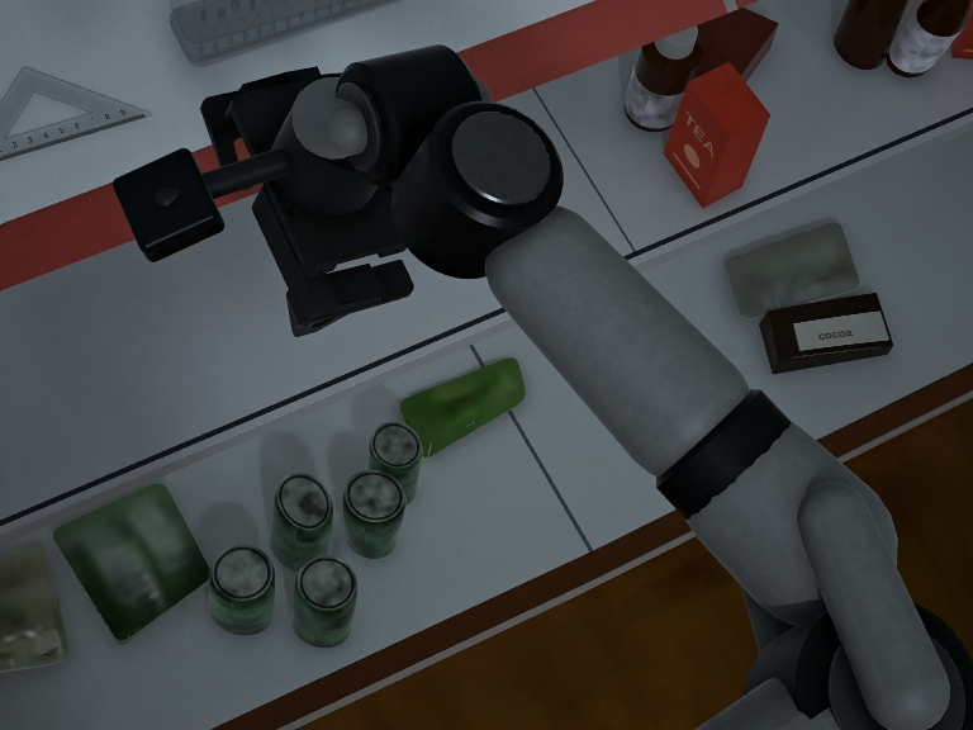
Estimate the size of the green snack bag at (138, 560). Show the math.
True size ≈ 13.4 cm
Opposite edges: (105, 505), (169, 612)
Apparent size = √((169 − 105)² + (612 − 505)²) = 125 px
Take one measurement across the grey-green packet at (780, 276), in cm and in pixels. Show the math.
True size ≈ 15.0 cm
Opposite edges: (733, 293), (851, 253)
Apparent size = √((851 − 733)² + (293 − 253)²) = 125 px
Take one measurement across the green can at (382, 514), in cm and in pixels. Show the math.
True size ≈ 6.2 cm
Opposite edges: (343, 514), (404, 514)
Apparent size = 404 − 343 = 61 px
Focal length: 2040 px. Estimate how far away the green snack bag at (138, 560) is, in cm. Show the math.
Depth = focal length × true size / apparent size = 2040 × 13.4 / 125 = 218.7 cm
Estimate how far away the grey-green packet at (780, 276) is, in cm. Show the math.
Depth = focal length × true size / apparent size = 2040 × 15.0 / 125 = 244.8 cm
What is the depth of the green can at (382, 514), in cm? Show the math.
Depth = focal length × true size / apparent size = 2040 × 6.2 / 61 = 207.3 cm
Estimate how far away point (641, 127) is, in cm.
176.9
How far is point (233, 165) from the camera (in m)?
1.001
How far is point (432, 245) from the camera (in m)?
0.909
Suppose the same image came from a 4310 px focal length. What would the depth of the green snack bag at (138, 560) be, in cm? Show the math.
Depth = focal length × true size / apparent size = 4310 × 13.4 / 125 = 462.0 cm
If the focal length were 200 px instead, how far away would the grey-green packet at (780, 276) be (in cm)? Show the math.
Depth = focal length × true size / apparent size = 200 × 15.0 / 125 = 24.0 cm
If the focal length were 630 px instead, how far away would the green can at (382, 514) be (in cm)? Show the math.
Depth = focal length × true size / apparent size = 630 × 6.2 / 61 = 64.0 cm
